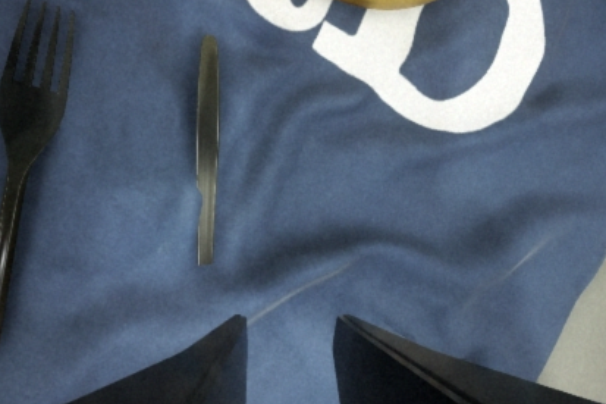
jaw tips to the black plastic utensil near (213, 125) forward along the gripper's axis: 11.1 cm
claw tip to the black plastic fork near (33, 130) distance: 13.4 cm
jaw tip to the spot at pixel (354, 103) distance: 14.6 cm
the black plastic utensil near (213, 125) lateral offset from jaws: Left: 2.7 cm
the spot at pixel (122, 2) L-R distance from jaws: Left: 6.3 cm
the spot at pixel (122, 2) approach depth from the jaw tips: 13.5 cm
